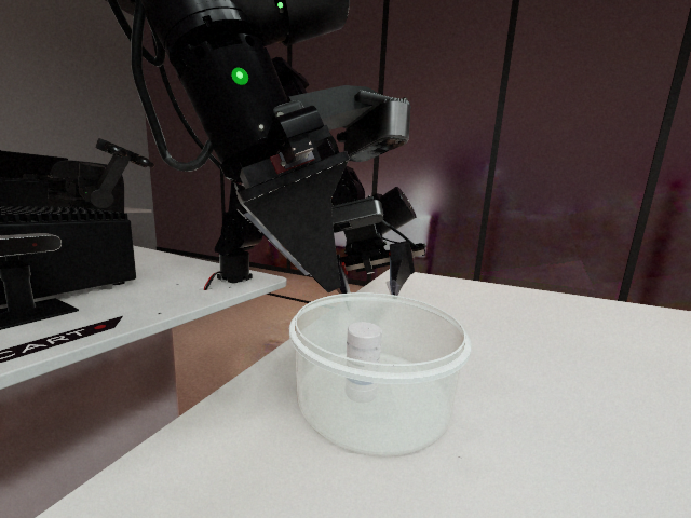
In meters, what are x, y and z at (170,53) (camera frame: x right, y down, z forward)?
(-0.099, -0.116, 0.163)

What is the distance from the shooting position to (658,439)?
9.37 inches

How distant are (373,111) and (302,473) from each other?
25.2 cm

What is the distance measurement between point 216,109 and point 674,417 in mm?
453

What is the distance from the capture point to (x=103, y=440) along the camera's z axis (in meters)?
0.512

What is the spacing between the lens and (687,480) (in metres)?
0.202

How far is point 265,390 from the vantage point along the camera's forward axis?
0.277m

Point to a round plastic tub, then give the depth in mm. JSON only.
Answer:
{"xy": [367, 400], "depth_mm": 197}

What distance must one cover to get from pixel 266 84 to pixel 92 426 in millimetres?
640

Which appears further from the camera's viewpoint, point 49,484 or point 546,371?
point 49,484

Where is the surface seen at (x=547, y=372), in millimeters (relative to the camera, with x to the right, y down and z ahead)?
(230, 130, 328)

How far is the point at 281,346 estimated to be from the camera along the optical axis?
35.8cm

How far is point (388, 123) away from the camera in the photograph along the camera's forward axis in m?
0.187

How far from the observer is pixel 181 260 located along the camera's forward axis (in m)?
0.799

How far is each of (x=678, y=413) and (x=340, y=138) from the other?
0.402m

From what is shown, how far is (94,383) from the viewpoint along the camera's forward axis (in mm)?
489

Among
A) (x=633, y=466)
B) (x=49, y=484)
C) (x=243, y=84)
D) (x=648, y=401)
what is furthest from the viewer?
(x=49, y=484)

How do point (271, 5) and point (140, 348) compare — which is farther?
point (140, 348)
